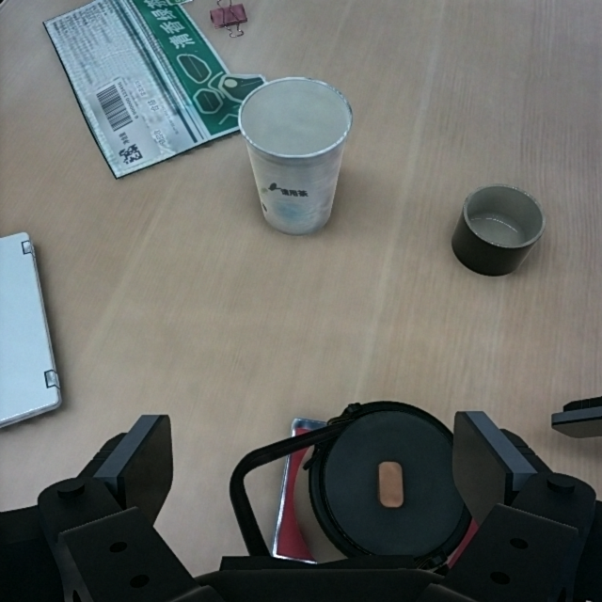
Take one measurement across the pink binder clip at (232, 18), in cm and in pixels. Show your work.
True size: about 3.7 cm
Edges: (210, 18), (247, 18)
Apparent size = 247 - 210 = 37 px
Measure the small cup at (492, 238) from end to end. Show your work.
True size: about 6.7 cm
Edges: (476, 272), (518, 188)
Apparent size = sqrt((518 - 476)^2 + (272 - 188)^2) = 94 px
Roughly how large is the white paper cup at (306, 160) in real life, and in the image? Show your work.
True size: about 10.7 cm
Edges: (283, 78), (325, 223)
Apparent size = sqrt((325 - 283)^2 + (223 - 78)^2) = 151 px
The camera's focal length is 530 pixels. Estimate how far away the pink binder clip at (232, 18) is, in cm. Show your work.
Distance from the camera = focal length * true size / apparent size = 530 * 3.7 / 37 = 53.0 cm
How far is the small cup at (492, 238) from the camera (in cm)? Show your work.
Distance from the camera = focal length * true size / apparent size = 530 * 6.7 / 94 = 37.8 cm
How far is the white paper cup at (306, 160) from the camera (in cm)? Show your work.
Distance from the camera = focal length * true size / apparent size = 530 * 10.7 / 151 = 37.6 cm
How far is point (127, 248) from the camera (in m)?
0.40
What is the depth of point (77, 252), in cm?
39.9
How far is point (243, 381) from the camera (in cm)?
34.8
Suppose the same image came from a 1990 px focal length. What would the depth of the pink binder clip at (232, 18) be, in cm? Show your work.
Distance from the camera = focal length * true size / apparent size = 1990 * 3.7 / 37 = 199.0 cm
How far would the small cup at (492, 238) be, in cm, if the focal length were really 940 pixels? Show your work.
Distance from the camera = focal length * true size / apparent size = 940 * 6.7 / 94 = 67.0 cm
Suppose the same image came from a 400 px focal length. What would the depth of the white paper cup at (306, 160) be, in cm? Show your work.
Distance from the camera = focal length * true size / apparent size = 400 * 10.7 / 151 = 28.3 cm
